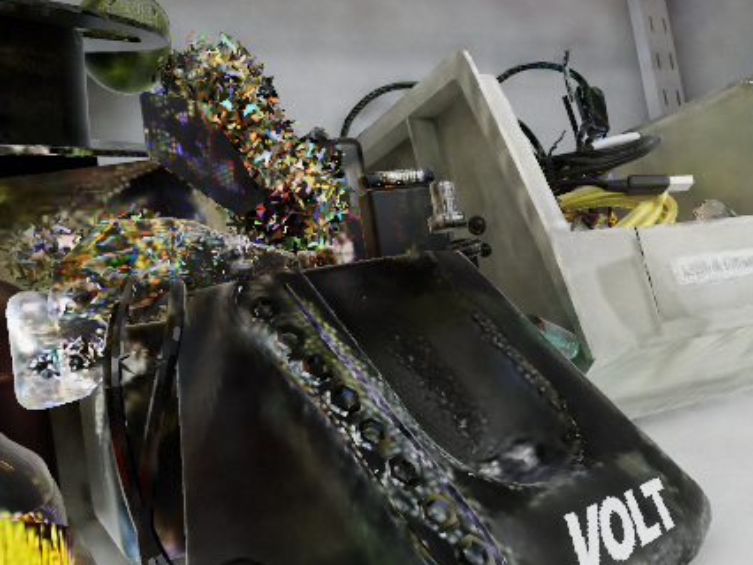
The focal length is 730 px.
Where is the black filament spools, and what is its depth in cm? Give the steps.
Pixel: (13, 52)
Opposite edges: (47, 155), (62, 3)
Span in pixels = √((62 − 47)² + (155 − 3)²) = 153 px
True span ≈ 5.8 cm
Distance from the camera = focal length × true span ÷ span in pixels = 730 × 5.8 ÷ 153 = 27.7 cm
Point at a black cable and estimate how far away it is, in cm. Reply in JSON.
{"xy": [605, 150], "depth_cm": 38.1}
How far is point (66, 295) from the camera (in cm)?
19.3
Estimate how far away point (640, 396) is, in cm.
33.0
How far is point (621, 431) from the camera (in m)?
0.18
